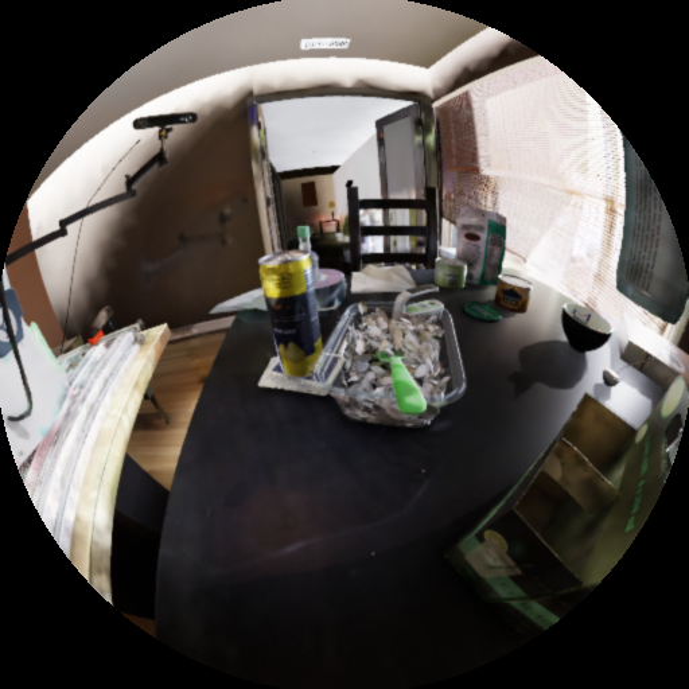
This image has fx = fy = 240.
**Which is closer: pixel (234,467), the bowl at (594,334)?**
Closer: pixel (234,467)

**Can you estimate how far the chair at (357,206) is from the bowl at (594,334)?**
Estimated: 995 mm.

**Determine the distance from pixel (234,467) to pixel (591,400).**
Looks like 306 mm.

**Estimate the real-world distance between pixel (403,381) and pixel (420,479).**
Around 92 mm.

